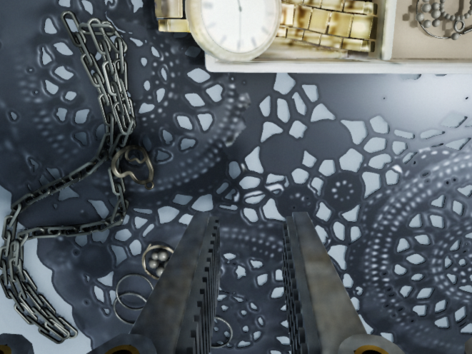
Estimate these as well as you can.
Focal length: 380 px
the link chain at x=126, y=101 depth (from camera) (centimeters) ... 17
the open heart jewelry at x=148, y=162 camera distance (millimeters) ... 180
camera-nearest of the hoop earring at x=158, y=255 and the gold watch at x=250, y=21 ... gold watch
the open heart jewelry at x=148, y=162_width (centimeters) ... 2
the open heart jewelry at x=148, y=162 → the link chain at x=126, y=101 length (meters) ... 0.03
